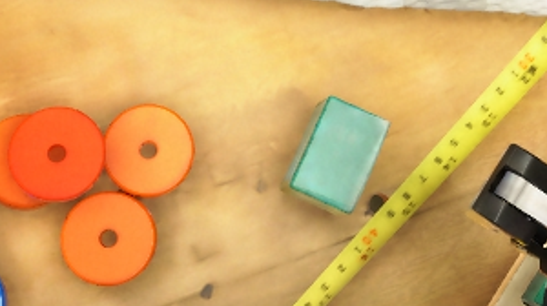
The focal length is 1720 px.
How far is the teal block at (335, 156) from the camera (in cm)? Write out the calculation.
Actual span ~ 4.3 cm
Opposite edges: (314, 205), (357, 107)
Span in the image = sqrt((357 - 314)**2 + (205 - 107)**2) = 107 px
Distance from the camera = focal length * actual span / span in the image = 1720 * 4.3 / 107 = 69.1 cm
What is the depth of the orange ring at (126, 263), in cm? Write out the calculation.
Actual span ~ 3.7 cm
Opposite edges: (60, 238), (156, 238)
Span in the image = 156 - 60 = 96 px
Distance from the camera = focal length * actual span / span in the image = 1720 * 3.7 / 96 = 66.3 cm
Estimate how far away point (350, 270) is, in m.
0.695
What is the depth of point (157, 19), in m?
0.696
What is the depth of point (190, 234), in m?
0.690
